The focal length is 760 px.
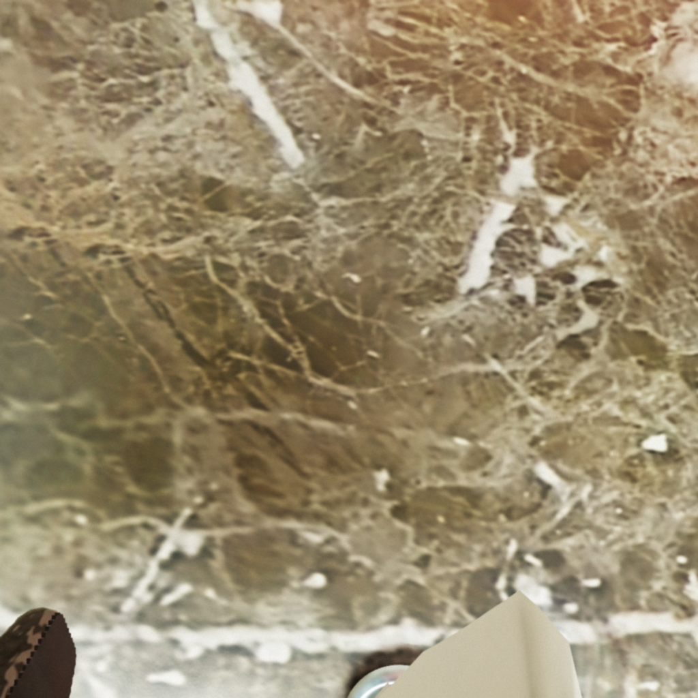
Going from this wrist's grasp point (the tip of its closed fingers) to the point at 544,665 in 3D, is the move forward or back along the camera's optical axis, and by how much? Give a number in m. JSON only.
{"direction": "back", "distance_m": 0.097}

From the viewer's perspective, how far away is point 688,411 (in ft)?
0.647

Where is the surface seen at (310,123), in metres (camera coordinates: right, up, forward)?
(-0.010, 0.059, 0.199)

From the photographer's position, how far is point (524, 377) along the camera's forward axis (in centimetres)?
19.7

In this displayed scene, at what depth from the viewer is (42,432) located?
0.196m

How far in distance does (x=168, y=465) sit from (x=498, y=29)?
5.63 inches

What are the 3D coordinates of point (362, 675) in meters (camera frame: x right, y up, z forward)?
(0.003, -0.084, 0.194)

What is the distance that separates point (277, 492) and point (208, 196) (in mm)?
79

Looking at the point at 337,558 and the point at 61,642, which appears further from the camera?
the point at 337,558

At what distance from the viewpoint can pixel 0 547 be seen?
19.5 centimetres

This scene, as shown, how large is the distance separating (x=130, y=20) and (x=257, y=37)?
0.034m

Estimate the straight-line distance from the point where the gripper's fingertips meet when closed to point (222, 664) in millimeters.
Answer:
92

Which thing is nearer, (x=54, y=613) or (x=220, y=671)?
(x=54, y=613)

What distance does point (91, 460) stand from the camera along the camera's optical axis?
19.6 centimetres

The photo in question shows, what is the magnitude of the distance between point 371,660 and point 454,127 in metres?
0.139

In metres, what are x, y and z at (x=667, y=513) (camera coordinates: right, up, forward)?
(0.082, -0.042, 0.196)

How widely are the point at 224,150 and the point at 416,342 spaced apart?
7.1cm

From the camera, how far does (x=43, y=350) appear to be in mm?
197

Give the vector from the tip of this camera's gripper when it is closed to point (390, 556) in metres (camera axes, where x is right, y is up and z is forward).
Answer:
(0.021, -0.010, 0.082)

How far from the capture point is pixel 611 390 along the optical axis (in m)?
0.197

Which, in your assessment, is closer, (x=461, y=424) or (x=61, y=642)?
(x=61, y=642)

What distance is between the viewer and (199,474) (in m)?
0.196

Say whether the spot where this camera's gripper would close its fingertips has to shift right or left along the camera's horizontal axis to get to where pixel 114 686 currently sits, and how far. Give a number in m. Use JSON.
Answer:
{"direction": "left", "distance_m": 0.049}

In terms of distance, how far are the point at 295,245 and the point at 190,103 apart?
46mm

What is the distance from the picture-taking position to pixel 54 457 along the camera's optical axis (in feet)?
0.643
